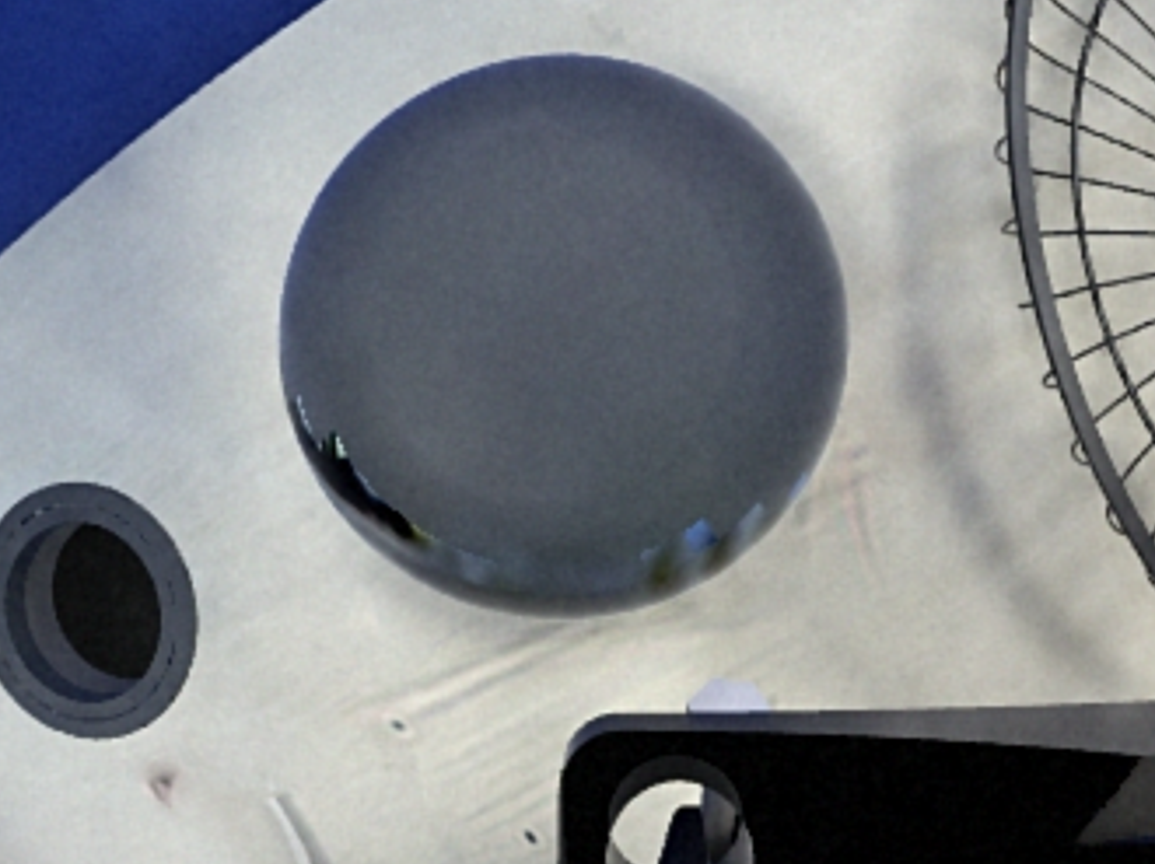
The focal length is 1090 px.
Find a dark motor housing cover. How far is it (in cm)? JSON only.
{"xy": [477, 400], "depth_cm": 16.0}
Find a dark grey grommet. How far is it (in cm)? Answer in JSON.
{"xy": [1, 596], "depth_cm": 28.8}
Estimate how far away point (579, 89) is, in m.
0.159
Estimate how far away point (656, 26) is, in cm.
26.9
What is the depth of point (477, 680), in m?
0.293
